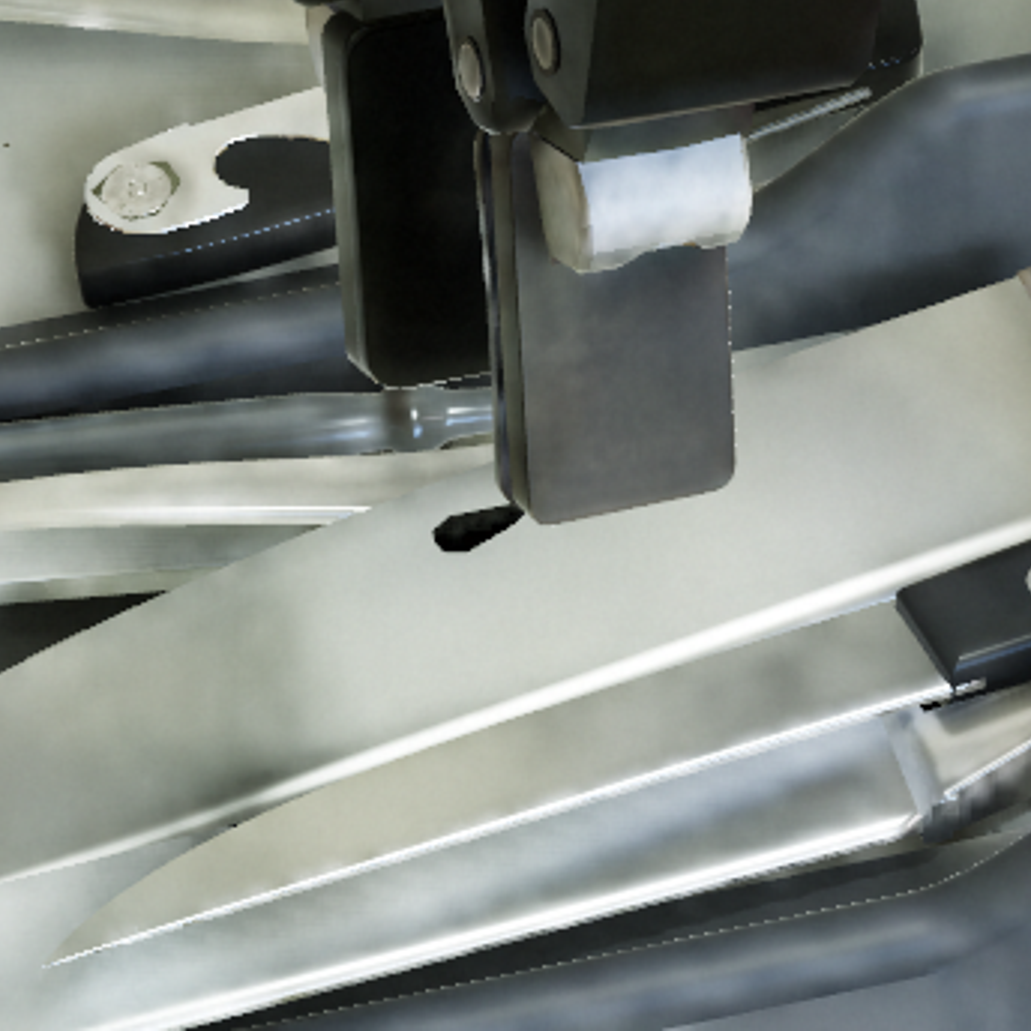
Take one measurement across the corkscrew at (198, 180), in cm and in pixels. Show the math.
Physical size: about 2.3 cm
Opposite edges: (183, 123), (225, 278)
Apparent size = sqrt((225 - 183)^2 + (278 - 123)^2) = 161 px
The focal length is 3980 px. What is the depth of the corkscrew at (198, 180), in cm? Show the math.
Distance = focal length * physical size / apparent size = 3980 * 2.3 / 161 = 56.9 cm
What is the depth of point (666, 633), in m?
0.493
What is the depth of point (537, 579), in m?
0.496
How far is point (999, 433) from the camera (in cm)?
51.0
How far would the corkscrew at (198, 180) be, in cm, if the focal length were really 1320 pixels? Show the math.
Distance = focal length * physical size / apparent size = 1320 * 2.3 / 161 = 18.9 cm
